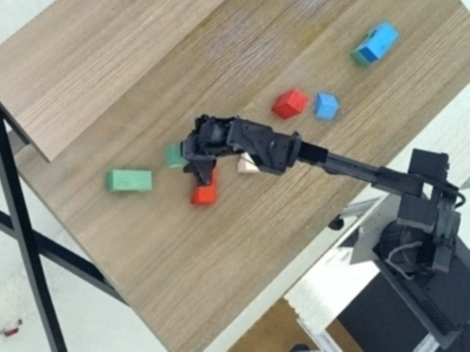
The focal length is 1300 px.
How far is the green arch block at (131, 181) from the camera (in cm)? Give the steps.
Real size: about 6.6 cm
Edge pixels: (107, 181), (151, 181)
Apparent size = 151 - 107 = 44 px
Depth = focal length * real size / apparent size = 1300 * 6.6 / 44 = 195.0 cm
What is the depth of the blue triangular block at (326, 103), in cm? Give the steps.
Real size: about 4.0 cm
Edge pixels: (324, 118), (328, 94)
Apparent size = sqrt((328 - 324)^2 + (118 - 94)^2) = 24 px
Depth = focal length * real size / apparent size = 1300 * 4.0 / 24 = 216.7 cm
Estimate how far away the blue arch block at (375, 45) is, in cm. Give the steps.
Real size: about 6.6 cm
Edge pixels: (365, 58), (391, 27)
Apparent size = sqrt((391 - 365)^2 + (58 - 27)^2) = 40 px
Depth = focal length * real size / apparent size = 1300 * 6.6 / 40 = 214.5 cm
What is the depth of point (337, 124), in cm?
210.2
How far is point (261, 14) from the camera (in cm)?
208.2
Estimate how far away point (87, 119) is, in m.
1.80
